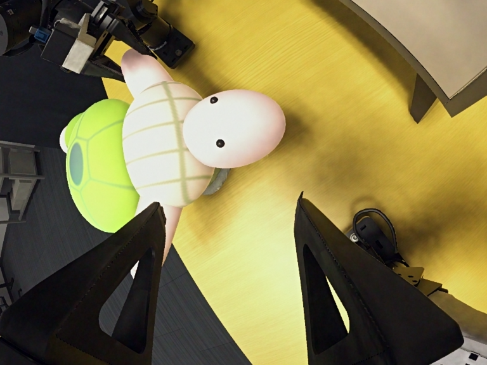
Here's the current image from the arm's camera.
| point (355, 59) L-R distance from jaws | 7 inches right |
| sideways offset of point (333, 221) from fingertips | 5 inches right |
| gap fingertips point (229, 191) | 11 inches |
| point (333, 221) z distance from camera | 13 inches |
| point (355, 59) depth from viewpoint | 12 inches |
